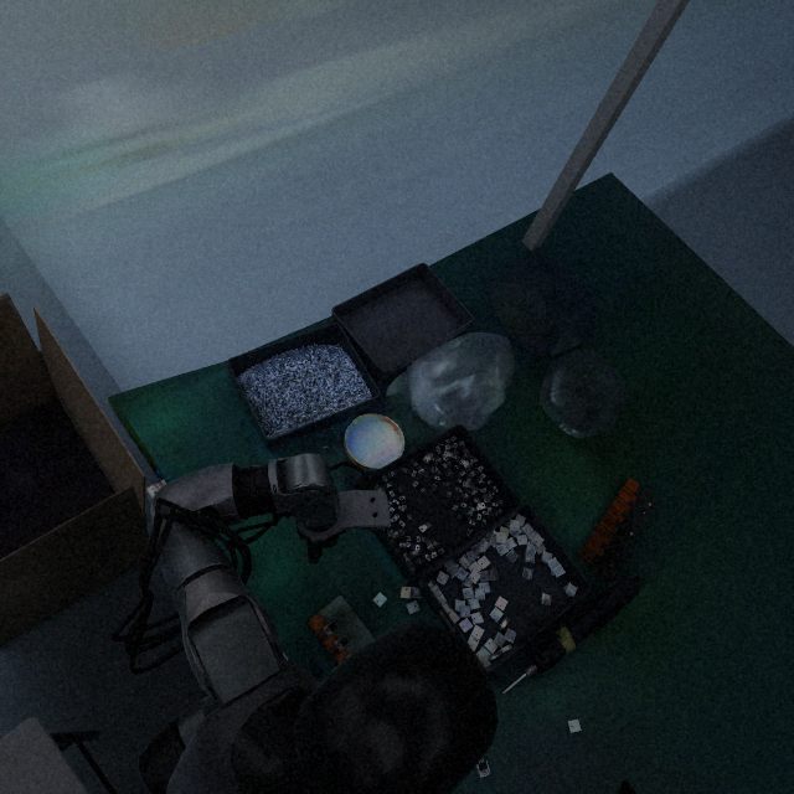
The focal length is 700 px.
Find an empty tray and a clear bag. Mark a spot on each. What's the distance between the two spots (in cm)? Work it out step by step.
Empty tray: at (417, 326), depth ≈ 126.3 cm
Clear bag: at (478, 371), depth ≈ 122.9 cm
Gap in the image plane ≈ 13.4 cm
Depth gap = 126.3 - 122.9 = 3.4 cm
Distance = sqrt(gap in the image plane^2 + depth gap^2) = sqrt(13.4^2 + 3.4^2) = 13.8 cm
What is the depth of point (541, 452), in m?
1.20
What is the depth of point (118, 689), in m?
1.53
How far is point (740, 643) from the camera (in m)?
1.11
